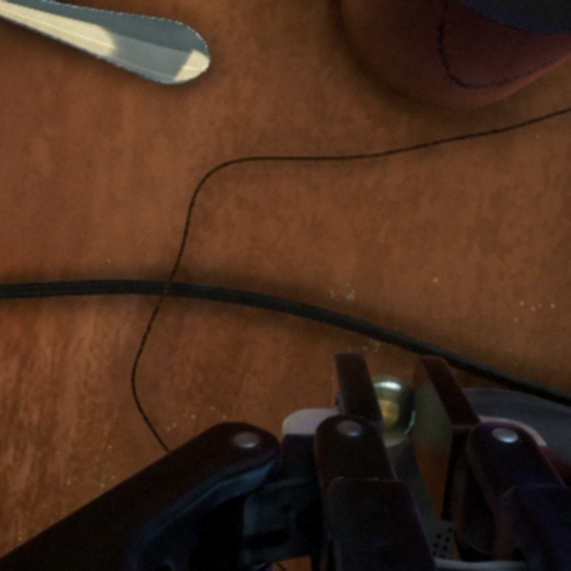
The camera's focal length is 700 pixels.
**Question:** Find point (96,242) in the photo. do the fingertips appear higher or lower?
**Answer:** lower

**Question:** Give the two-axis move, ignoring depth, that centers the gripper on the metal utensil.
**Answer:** 78mm to the left; 82mm up

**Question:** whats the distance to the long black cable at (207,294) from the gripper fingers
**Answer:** 99mm

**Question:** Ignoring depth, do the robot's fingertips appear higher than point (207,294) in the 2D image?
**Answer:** no

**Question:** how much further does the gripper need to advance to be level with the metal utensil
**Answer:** 108mm

